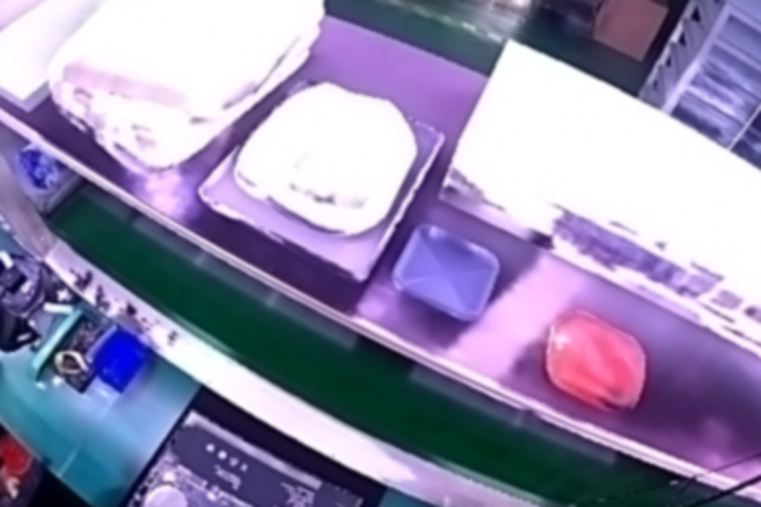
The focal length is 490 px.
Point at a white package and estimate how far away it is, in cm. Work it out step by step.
Pixel: (345, 146)
Edges: (263, 122), (399, 190)
Apparent size = sqrt((399 - 263)^2 + (190 - 122)^2) = 152 px
Actual size: about 16.6 cm
Depth = focal length * actual size / apparent size = 490 * 16.6 / 152 = 53.5 cm
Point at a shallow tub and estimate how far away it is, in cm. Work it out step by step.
Pixel: (453, 287)
Edges: (402, 253), (490, 294)
Apparent size = sqrt((490 - 402)^2 + (294 - 253)^2) = 97 px
Actual size: about 9.9 cm
Depth = focal length * actual size / apparent size = 490 * 9.9 / 97 = 50.0 cm
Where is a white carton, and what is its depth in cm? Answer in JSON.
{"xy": [689, 226], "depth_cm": 46.5}
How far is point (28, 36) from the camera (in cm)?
68.3
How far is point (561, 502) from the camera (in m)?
0.797
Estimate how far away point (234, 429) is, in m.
0.841
